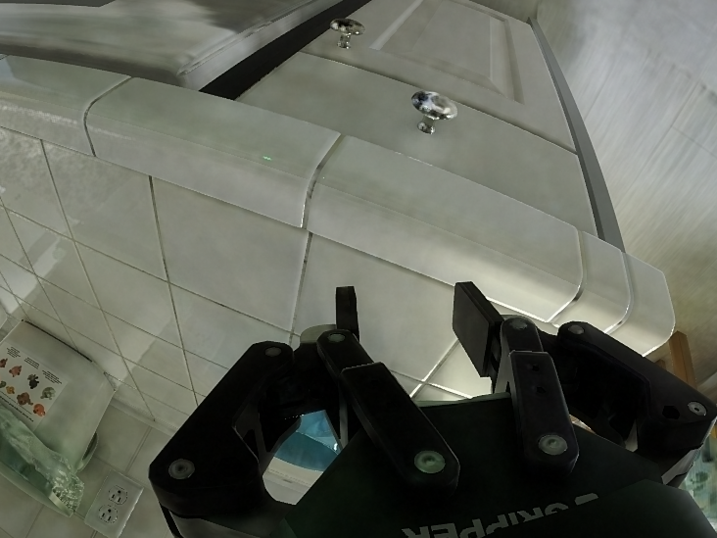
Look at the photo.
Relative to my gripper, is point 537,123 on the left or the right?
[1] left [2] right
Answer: 2
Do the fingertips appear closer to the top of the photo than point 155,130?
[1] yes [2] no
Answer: 2
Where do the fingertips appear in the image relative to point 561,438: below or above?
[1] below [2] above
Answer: 2
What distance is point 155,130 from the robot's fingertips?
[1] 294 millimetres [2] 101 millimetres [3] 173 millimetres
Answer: 3
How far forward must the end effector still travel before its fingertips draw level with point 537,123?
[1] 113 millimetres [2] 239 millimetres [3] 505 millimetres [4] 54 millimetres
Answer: 2
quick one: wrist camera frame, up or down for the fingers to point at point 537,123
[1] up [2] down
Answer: 1
